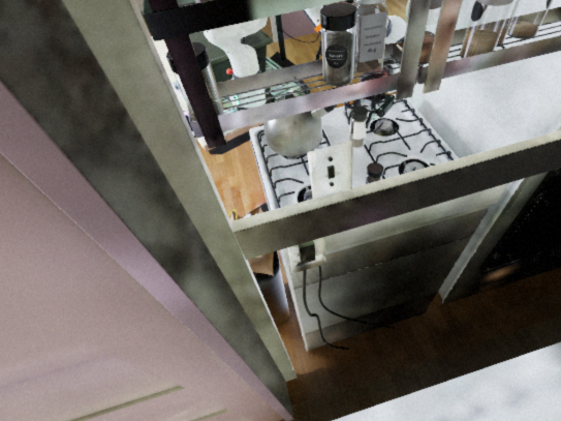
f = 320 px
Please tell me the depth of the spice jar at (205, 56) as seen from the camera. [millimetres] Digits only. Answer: 363
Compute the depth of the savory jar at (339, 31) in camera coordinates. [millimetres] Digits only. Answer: 387
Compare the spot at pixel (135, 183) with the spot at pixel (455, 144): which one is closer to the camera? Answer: spot at pixel (135, 183)
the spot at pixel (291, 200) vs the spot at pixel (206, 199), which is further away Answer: spot at pixel (291, 200)
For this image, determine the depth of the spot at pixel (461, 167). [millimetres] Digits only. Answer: 594
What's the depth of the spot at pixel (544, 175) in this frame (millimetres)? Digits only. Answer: 850
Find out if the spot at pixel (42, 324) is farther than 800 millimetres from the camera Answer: no
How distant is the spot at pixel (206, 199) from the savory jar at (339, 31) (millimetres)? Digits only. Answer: 296
